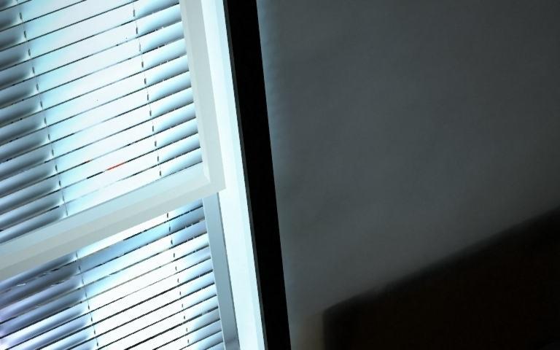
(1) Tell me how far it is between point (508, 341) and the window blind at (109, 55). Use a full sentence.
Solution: The distance from point (508, 341) to the window blind at (109, 55) is 5.7 feet.
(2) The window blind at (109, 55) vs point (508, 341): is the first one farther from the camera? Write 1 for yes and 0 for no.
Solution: 0
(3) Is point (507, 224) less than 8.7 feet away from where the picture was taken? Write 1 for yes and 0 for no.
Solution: 0
